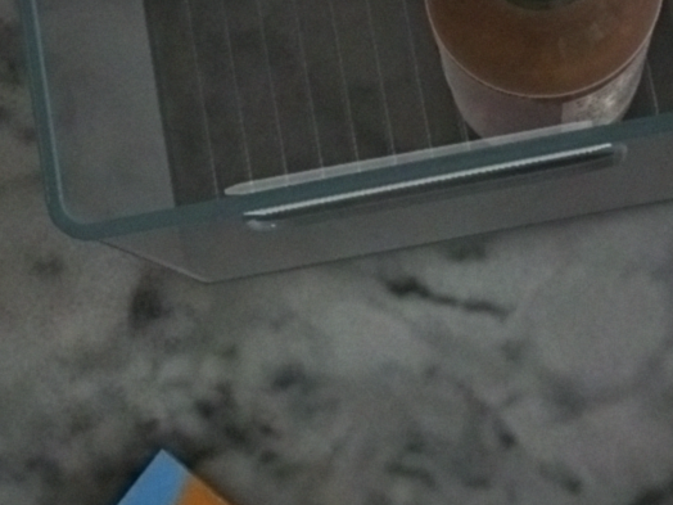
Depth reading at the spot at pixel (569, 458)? 43.9 cm
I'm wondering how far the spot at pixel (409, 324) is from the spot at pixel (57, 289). 9.8 cm
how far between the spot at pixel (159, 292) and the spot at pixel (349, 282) 5.2 cm
